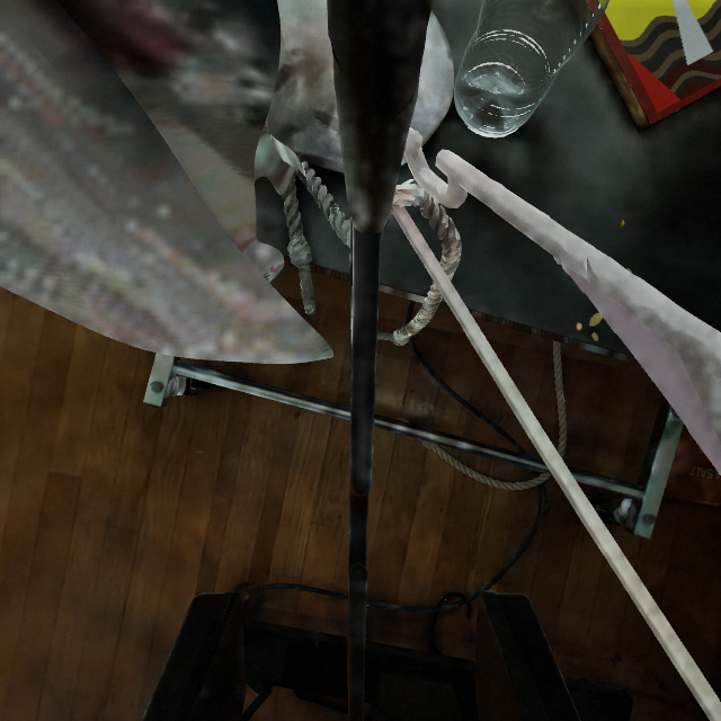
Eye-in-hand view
To grasp the white coat hanger at (638, 313), the jaws have to slide right.
The end effector points straight at the surface at (444, 278) after shifting 0.04 m to the right and 0.04 m up.
For alignment with the surface at (454, 133), the direction of travel is right.
The approach-axis offset between the TCP and the surface at (444, 278) is 0.18 m.
